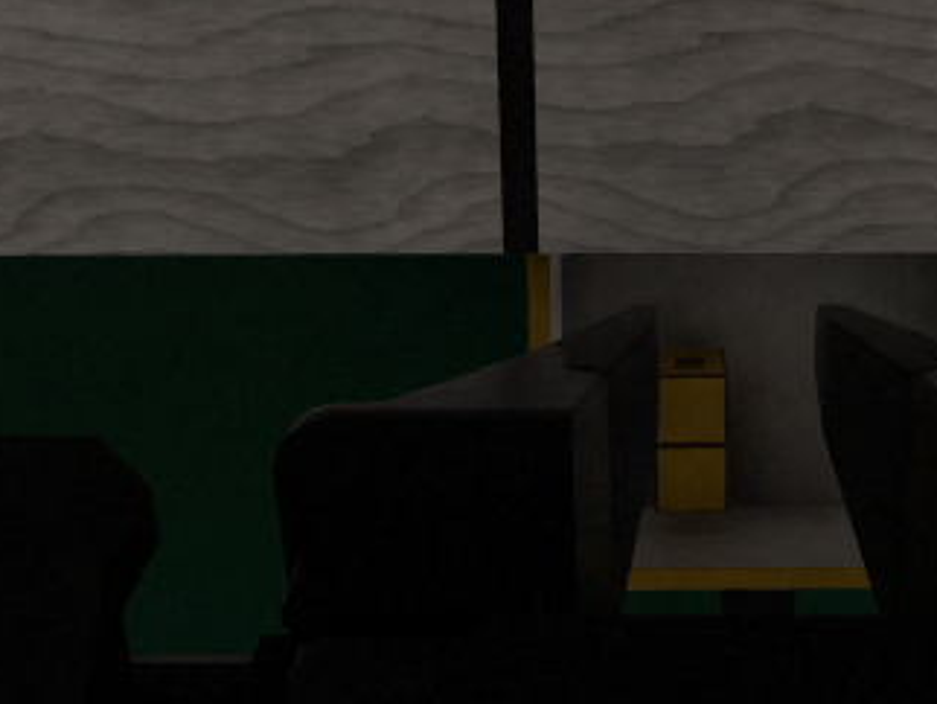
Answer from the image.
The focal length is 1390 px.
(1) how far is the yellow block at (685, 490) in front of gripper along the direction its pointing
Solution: 3.9 centimetres
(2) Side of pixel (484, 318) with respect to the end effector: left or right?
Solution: left
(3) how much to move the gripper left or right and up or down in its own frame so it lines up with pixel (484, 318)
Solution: 5.5 centimetres left, then 6.0 centimetres down
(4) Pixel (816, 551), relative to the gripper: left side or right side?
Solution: right
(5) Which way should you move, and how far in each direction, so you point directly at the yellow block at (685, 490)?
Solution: 0.7 centimetres left, then 5.8 centimetres down
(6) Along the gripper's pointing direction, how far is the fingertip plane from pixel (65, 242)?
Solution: 2.8 centimetres
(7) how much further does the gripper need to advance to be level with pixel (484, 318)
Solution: 11.0 centimetres
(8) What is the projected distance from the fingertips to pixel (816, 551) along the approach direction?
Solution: 3.4 centimetres
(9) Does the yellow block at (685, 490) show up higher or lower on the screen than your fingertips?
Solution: lower
